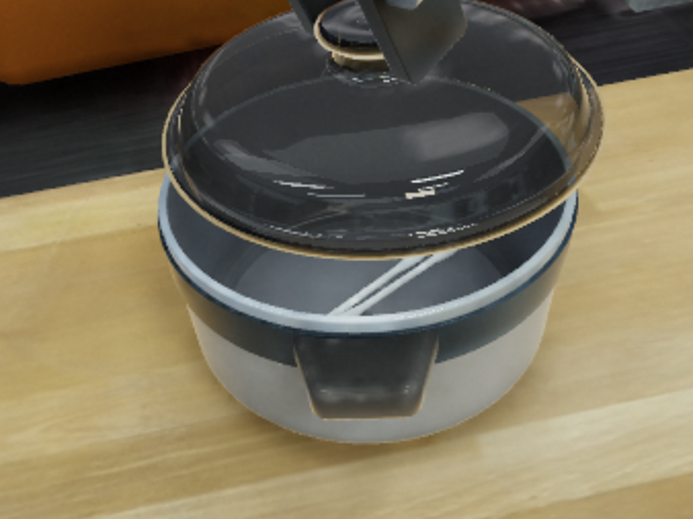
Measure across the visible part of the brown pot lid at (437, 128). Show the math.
Actual size ≈ 12.1 cm
Edge pixels: (164, 128), (606, 128)
Size in the image = 606 − 164 = 442 px
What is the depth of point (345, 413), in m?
0.188
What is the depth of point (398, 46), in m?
0.188
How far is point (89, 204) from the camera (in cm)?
34.5
